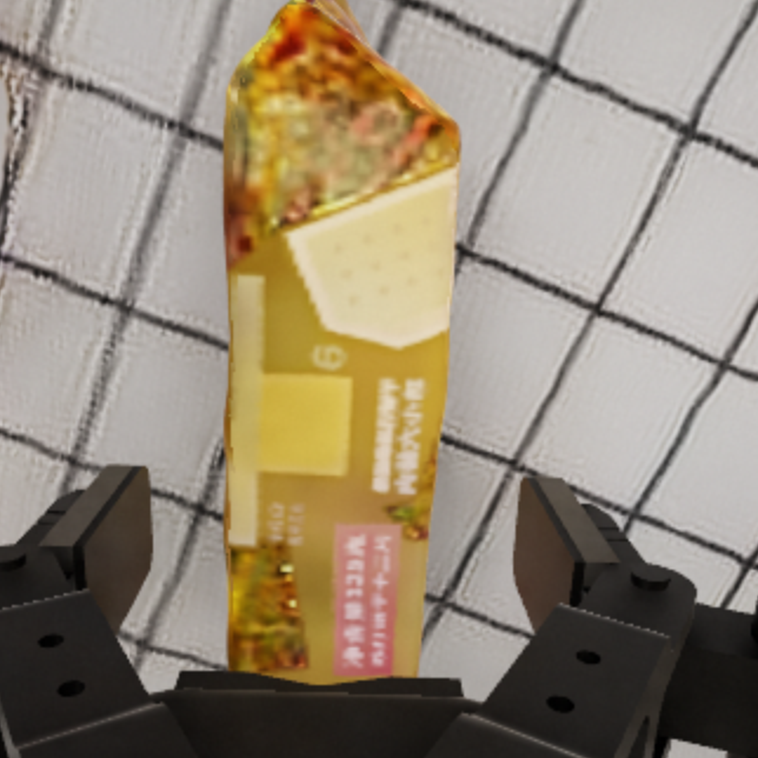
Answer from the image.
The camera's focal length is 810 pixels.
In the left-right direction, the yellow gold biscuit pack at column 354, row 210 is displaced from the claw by 0.4 cm right.
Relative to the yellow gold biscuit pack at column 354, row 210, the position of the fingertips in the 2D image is lower.
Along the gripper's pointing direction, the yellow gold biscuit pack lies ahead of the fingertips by 1.7 cm.
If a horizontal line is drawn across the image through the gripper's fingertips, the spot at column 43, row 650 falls below it.
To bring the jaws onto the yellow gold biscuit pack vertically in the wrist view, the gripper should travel 5.6 cm up.
